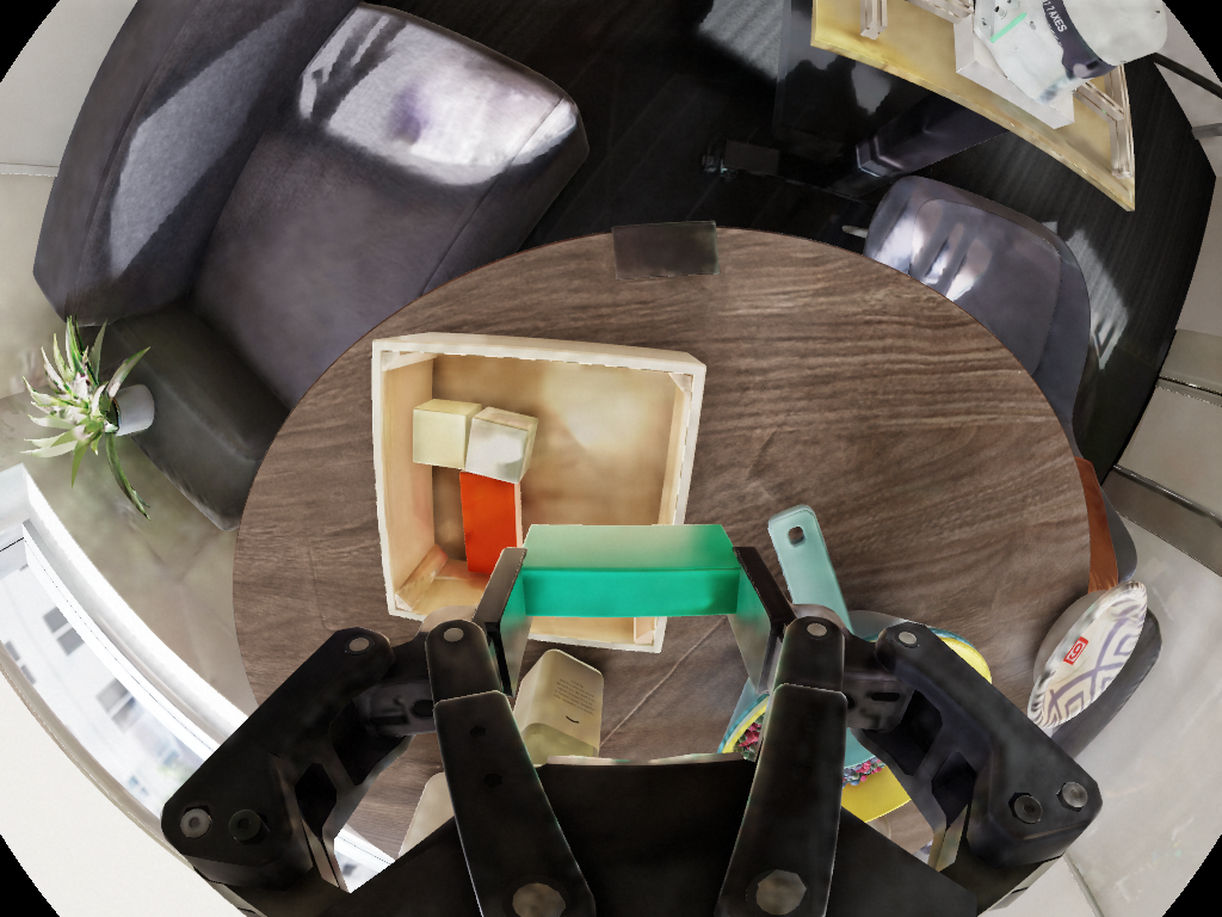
Q: Could you work out the distance between the white patterned dish seen at (1071, 690) and the light teal utensil seen at (816, 570)? A rough figure will do.
A: Approx. 15 inches.
Q: Is the plain block seen at (433, 441) or the white patterned dish seen at (1071, 690) the nearer one?
A: The plain block.
Q: Longest visible extent of the green block seen at (604, 588)? A rough figure will do.
A: Approx. 2 inches.
Q: Between the green block seen at (604, 588) and the potted plant, which is further from where the shot was taken?
A: The potted plant.
